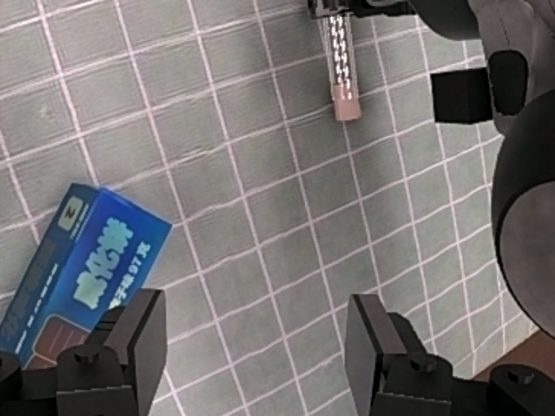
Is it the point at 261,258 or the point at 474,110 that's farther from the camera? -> The point at 261,258
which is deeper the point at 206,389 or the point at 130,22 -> The point at 206,389
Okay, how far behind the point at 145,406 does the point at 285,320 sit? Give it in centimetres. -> About 32.5cm
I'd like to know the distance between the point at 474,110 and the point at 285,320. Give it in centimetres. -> About 23.8cm
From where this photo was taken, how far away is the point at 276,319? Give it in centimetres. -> About 45.0cm
